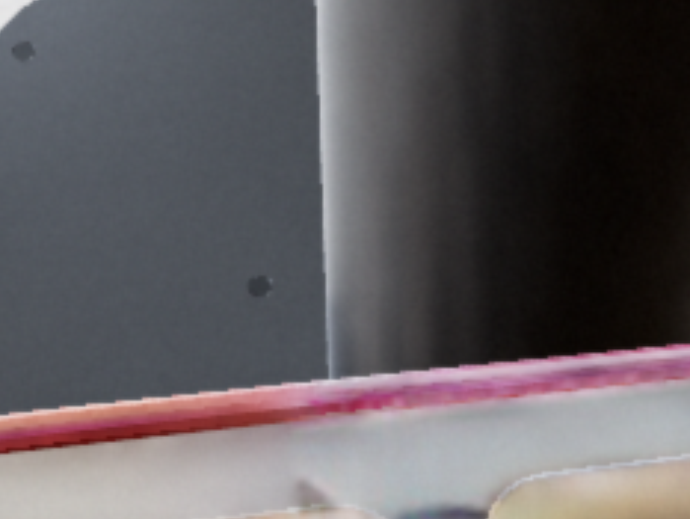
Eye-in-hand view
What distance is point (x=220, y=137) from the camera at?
1062 mm from the camera.
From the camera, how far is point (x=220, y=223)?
Its depth is about 1032 mm.
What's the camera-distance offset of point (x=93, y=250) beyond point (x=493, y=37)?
Close to 520 mm.
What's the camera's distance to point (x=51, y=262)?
It's about 1020 mm away.
